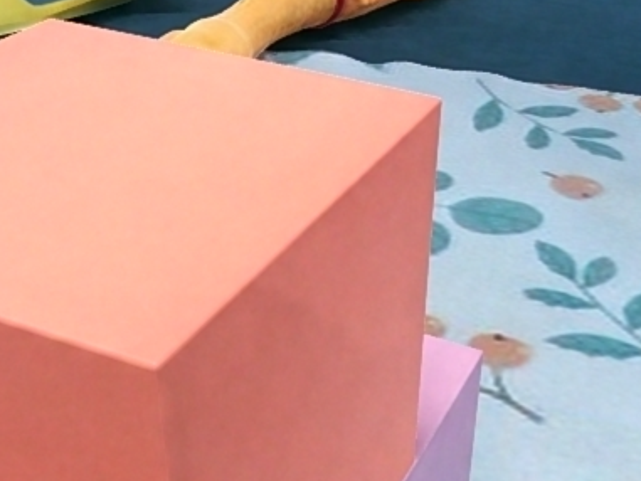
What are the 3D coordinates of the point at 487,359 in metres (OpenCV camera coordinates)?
(0.053, 0.038, 0.327)

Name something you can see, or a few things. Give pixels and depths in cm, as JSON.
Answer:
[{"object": "orange cube", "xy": [93, 241], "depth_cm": 11.5}]

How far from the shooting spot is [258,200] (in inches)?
4.82

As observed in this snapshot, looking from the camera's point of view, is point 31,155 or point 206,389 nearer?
point 206,389

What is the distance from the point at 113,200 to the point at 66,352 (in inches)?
1.05

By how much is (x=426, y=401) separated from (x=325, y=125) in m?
0.079

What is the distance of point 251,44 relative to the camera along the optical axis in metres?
0.505

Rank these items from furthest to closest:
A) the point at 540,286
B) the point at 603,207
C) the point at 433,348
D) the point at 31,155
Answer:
the point at 603,207 → the point at 540,286 → the point at 433,348 → the point at 31,155

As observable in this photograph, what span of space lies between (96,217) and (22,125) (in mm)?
28

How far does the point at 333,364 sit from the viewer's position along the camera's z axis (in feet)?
0.446

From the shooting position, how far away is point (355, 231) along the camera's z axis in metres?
0.131

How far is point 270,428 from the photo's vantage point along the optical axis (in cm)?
12.2

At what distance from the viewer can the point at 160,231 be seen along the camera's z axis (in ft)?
0.382

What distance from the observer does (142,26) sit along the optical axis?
1.920ft

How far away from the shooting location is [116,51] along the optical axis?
0.163 metres

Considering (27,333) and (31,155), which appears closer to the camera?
(27,333)

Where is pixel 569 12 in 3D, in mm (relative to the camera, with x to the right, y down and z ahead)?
(148, -135, 618)

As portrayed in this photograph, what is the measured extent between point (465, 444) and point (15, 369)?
134mm
